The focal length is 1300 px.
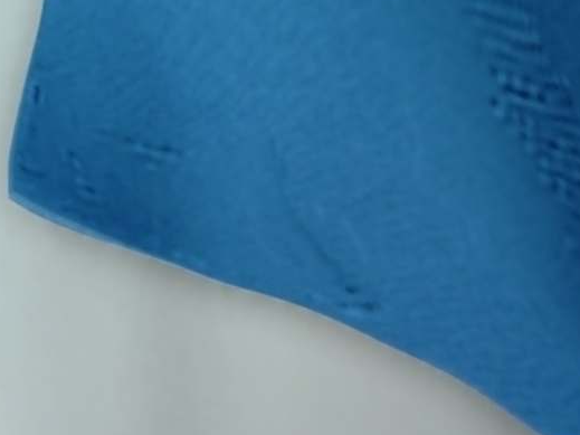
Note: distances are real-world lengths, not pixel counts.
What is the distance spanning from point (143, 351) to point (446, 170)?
0.06 metres

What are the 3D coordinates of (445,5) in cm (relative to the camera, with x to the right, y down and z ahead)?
(1.6, -2.2, 13.2)

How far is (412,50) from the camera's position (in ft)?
0.44

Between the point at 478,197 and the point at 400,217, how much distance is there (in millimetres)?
10

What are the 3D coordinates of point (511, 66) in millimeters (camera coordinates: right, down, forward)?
(23, -16, 135)

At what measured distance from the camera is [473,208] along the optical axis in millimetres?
139

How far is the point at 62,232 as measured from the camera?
171 mm

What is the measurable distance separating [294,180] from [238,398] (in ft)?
0.13

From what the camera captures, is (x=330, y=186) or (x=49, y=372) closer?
(x=330, y=186)

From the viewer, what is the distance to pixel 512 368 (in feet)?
0.49

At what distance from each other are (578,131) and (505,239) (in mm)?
14

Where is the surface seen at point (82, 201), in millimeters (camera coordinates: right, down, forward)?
(-25, -2, 155)

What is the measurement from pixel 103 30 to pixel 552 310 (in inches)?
2.46

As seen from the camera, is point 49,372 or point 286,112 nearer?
point 286,112

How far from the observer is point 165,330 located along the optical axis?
0.567 feet

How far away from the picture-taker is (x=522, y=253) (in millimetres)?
139

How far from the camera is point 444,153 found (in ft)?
0.45

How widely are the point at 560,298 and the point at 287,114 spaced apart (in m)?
0.04

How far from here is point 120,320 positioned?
0.17 meters

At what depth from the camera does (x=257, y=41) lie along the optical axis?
0.14 meters
